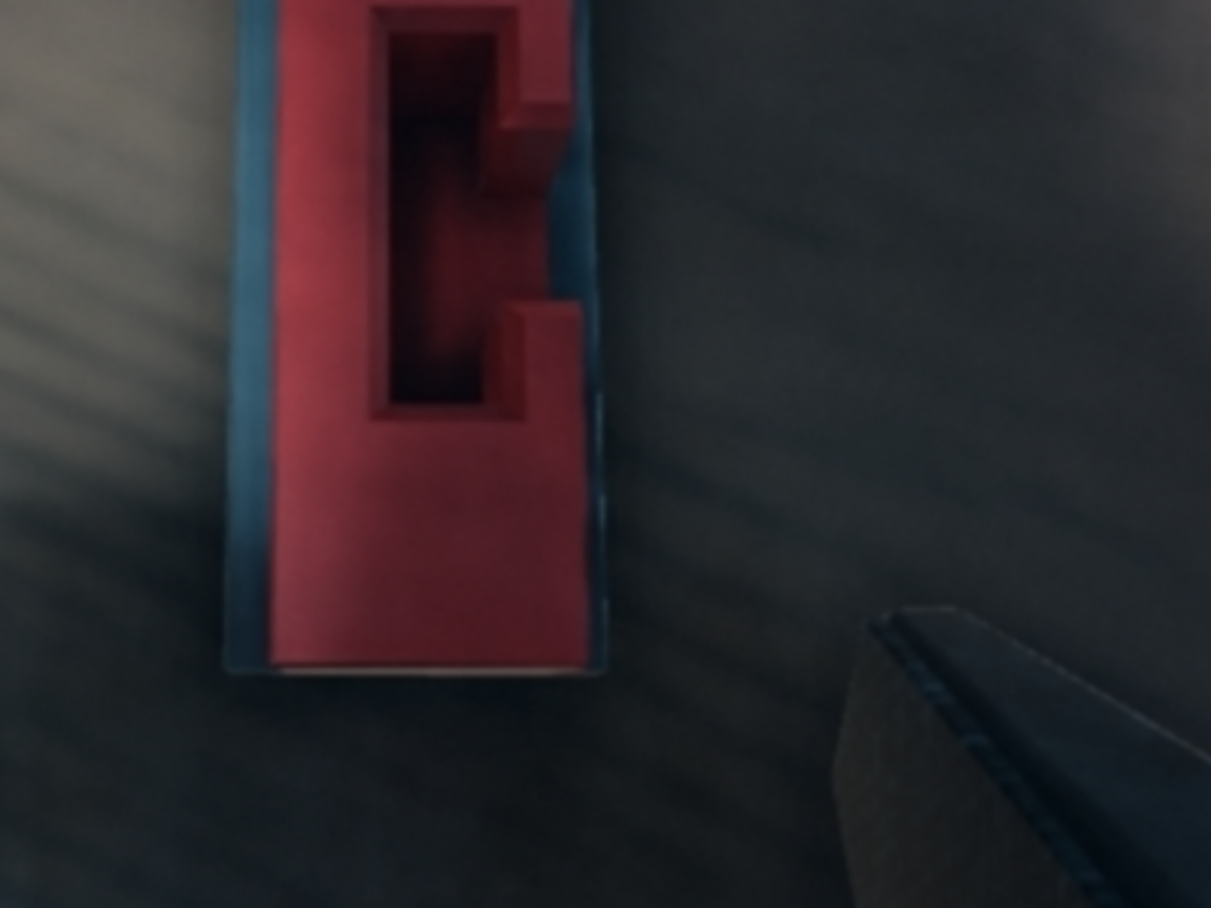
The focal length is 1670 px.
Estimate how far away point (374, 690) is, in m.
0.116
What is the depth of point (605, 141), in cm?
12.5
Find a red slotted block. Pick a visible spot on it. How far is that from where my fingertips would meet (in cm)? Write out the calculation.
Where the fingertips would meet: pixel (391, 706), depth ≈ 9.7 cm
Red slotted block: pixel (396, 499), depth ≈ 9.3 cm
Ahead = object depth - fingertip depth = 9.3 - 9.7 = -0.4 cm
Right of the fingertips ≈ 0.0 cm
Down from the fingertips ≈ -1.3 cm
Total distance = sqrt(ahead^2 + right^2 + down^2) = sqrt((-0.4)^2 + 0.0^2 + (-1.3)^2) = 1.4 cm
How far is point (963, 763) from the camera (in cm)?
7.9
